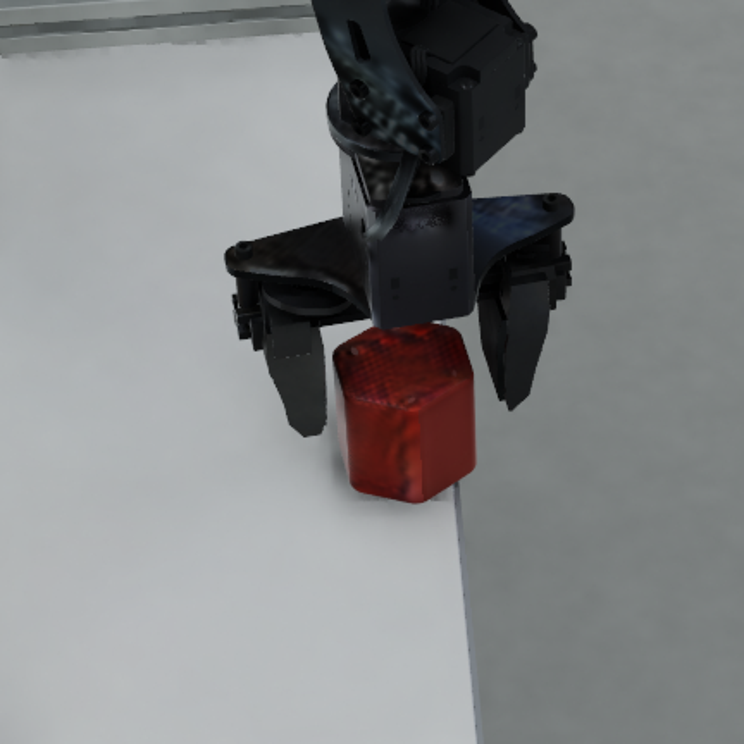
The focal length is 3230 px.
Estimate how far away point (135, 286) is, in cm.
105.2
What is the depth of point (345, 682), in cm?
93.1
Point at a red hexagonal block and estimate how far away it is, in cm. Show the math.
Position in the image: (378, 381)
Edge pixels: (337, 419), (475, 409)
Apparent span = sqrt((475 - 337)^2 + (419 - 409)^2) = 138 px
Physical span ≈ 4.2 cm
Distance = focal length * physical span / apparent span = 3230 * 4.2 / 138 = 98.3 cm
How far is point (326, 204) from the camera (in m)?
1.084
